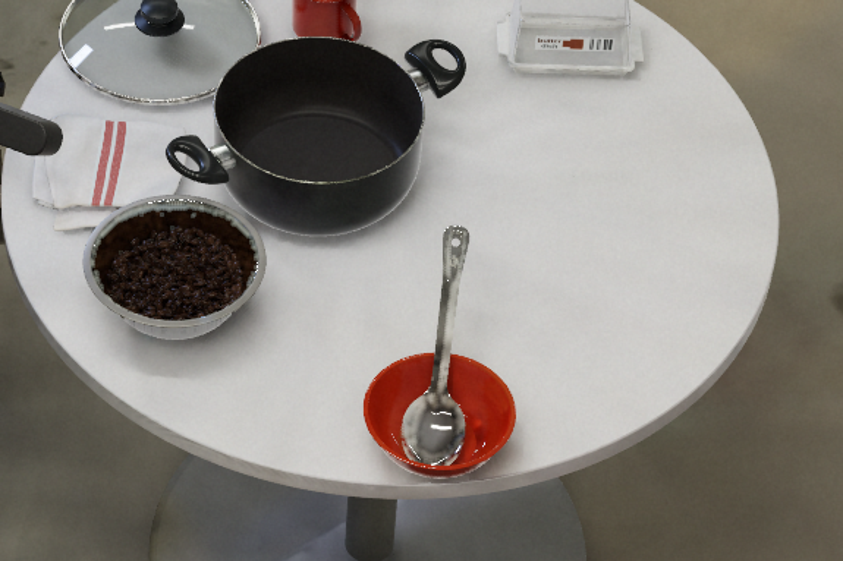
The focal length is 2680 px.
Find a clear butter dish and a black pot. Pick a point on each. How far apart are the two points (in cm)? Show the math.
Clear butter dish: at (506, 51), depth ≈ 329.0 cm
Black pot: at (311, 98), depth ≈ 321.8 cm
Offset in the image plane ≈ 24.4 cm
Depth offset = 329.0 - 321.8 = 7.2 cm
Total distance = √(offset in the image plane² + depth offset²) = √(24.4² + 7.2²) = 25.4 cm
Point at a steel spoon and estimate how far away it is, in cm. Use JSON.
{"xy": [422, 435], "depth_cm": 288.9}
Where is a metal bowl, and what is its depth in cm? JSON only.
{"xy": [140, 217], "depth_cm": 300.2}
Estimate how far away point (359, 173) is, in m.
3.159
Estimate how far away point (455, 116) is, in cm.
323.8
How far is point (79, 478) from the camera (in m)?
3.760
